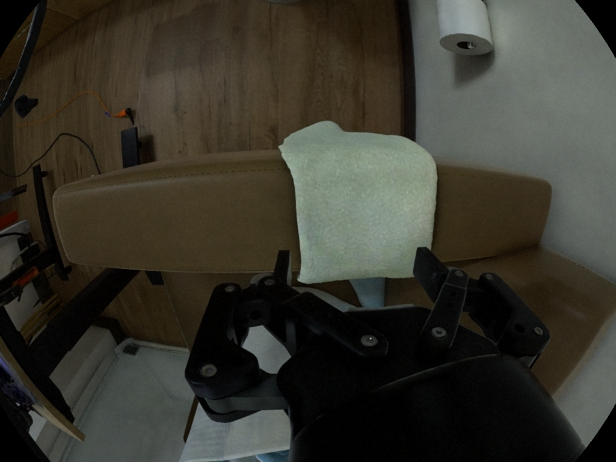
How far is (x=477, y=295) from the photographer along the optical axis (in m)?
0.10

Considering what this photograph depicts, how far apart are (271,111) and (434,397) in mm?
895

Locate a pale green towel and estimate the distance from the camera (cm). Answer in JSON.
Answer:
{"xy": [346, 229], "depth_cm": 20.2}

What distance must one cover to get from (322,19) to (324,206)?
899 mm

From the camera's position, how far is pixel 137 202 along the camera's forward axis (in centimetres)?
19.1

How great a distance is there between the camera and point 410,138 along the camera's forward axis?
2.568 feet

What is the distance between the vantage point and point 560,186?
0.774 ft

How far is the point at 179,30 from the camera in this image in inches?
24.91

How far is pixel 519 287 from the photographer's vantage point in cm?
19.8

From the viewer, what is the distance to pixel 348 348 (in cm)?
6.8

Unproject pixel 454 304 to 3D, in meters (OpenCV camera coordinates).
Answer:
(0.059, 0.029, 0.082)

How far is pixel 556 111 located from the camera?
210mm

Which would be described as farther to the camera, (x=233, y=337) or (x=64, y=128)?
(x=64, y=128)

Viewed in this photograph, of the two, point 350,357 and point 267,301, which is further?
point 267,301

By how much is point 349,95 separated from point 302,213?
2.514 feet

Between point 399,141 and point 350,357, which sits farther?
point 399,141

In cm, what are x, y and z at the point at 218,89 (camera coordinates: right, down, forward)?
(-32.6, -51.7, 74.3)

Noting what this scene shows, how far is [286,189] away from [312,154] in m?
0.04
